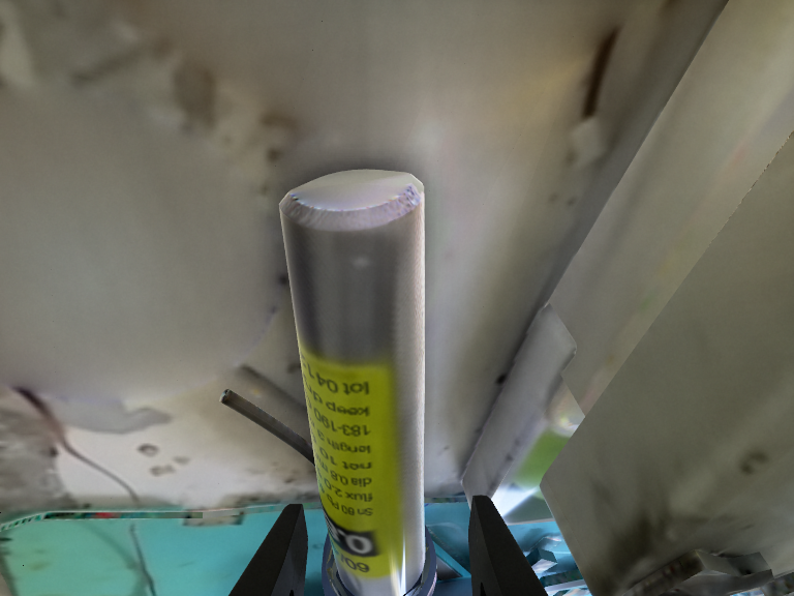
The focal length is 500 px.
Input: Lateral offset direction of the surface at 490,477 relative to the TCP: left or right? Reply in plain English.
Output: My answer: right.
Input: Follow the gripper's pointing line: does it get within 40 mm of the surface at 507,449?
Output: Yep.
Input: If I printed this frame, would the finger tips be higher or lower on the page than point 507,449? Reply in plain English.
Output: The finger tips are lower in the frame.
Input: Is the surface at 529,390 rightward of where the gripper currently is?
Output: Yep.
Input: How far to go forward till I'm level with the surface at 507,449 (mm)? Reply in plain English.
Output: Roughly 7 mm ahead of the tips.
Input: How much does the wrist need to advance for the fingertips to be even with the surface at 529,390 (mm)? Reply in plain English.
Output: Approx. 7 mm.
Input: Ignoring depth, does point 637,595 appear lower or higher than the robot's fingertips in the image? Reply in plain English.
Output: Point 637,595 is lower in the image.
